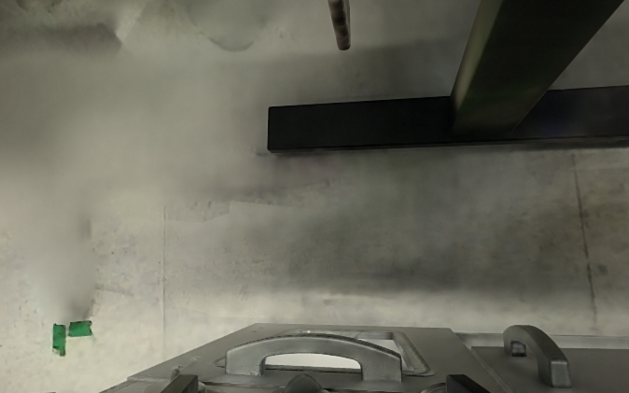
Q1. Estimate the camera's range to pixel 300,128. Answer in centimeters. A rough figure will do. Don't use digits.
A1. Sixty-five centimetres.

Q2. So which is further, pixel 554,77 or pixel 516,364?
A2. Pixel 554,77.

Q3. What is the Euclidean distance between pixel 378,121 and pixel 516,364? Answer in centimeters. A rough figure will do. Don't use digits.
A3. Thirty-seven centimetres.

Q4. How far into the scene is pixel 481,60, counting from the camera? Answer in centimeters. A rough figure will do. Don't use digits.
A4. Thirty-nine centimetres.

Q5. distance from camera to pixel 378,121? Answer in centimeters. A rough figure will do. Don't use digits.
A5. Sixty-three centimetres.

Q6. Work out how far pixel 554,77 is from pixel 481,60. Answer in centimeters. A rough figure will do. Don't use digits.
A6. Nine centimetres.

